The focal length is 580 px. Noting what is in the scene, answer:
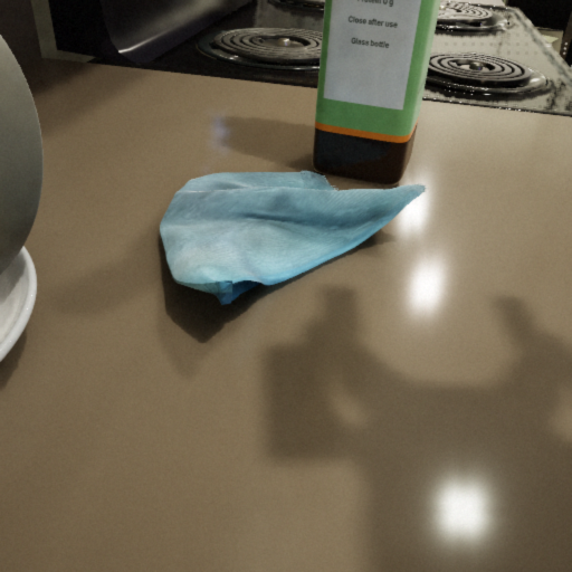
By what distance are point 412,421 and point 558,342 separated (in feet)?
0.338

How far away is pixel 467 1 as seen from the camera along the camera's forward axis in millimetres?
1255

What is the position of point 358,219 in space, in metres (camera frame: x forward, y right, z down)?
(0.358, 0.045, -0.041)

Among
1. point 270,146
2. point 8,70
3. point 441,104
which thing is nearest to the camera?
point 8,70

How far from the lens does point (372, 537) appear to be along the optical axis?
0.656 feet

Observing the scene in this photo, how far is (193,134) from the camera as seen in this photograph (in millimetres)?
509

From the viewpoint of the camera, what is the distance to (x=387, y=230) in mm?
383

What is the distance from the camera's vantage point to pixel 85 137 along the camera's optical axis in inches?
19.25

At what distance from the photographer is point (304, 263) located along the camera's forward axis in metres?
0.338

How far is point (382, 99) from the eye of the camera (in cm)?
40.3

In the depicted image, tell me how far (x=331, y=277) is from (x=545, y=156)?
0.957ft

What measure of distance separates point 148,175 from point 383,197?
18.5cm

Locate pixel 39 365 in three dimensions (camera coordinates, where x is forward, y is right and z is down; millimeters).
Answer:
(261, -112, 36)

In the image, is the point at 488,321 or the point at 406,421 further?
the point at 488,321

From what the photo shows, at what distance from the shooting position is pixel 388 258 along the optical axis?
35.4 centimetres

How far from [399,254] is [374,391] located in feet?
0.408

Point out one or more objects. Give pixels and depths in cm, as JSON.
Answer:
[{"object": "blue towel", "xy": [244, 226], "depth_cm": 36.0}, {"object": "bottle", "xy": [353, 66], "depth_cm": 39.7}]

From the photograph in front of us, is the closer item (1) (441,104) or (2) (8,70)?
(2) (8,70)
